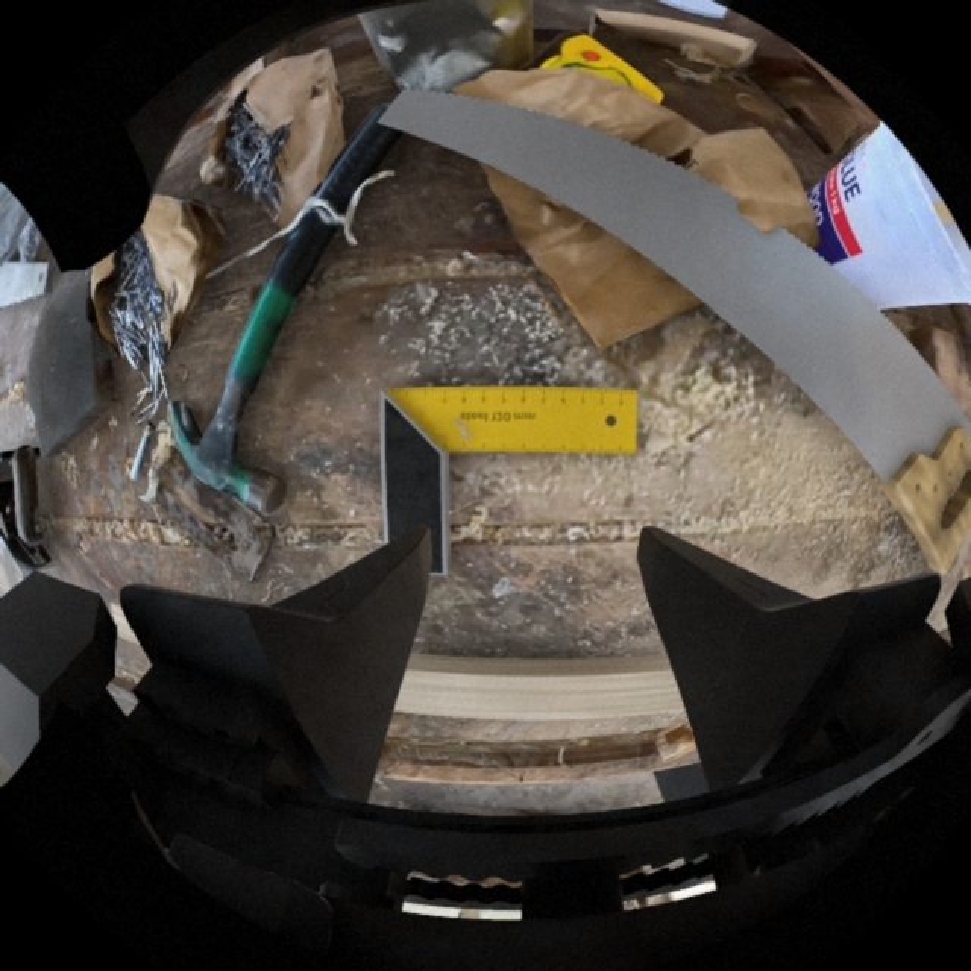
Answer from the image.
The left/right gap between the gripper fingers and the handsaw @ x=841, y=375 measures 183 millimeters to the right.
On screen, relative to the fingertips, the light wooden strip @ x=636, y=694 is lower.
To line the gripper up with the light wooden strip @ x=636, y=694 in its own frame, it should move 73 millimeters to the right and 134 millimeters down.
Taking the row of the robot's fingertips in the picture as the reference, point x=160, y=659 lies below it.
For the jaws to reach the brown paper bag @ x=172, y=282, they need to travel 215 millimeters to the left, 110 millimeters up and 102 millimeters forward.
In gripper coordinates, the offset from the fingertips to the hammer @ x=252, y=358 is 150 millimeters to the left, 52 millimeters up and 100 millimeters forward.
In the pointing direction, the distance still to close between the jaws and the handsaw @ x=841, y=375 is 82 millimeters.
